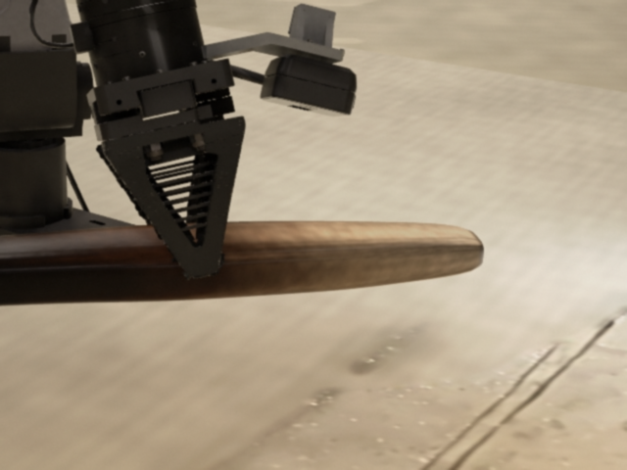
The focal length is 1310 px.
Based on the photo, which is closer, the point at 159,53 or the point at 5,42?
the point at 159,53

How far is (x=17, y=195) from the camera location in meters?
0.96

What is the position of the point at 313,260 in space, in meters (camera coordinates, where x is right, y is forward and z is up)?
(0.000, 0.653, -0.013)

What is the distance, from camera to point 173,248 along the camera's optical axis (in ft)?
2.06

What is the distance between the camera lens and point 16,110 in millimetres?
922

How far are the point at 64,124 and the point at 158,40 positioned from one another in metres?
0.34

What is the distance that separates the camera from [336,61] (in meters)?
0.65

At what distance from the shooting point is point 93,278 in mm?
628

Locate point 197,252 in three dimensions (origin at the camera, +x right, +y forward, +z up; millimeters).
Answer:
(-56, 633, -8)

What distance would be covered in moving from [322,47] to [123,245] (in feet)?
0.45

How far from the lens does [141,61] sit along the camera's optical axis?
624mm

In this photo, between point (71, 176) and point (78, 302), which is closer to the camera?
point (78, 302)

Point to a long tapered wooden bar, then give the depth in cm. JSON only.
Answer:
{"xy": [283, 271], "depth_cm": 65.0}

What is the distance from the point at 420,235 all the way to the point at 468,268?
1.22 inches

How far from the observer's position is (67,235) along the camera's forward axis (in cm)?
65.0

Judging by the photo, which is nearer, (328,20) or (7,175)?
(328,20)

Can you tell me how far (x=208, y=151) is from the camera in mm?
616

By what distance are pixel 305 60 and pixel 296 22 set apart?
0.04m
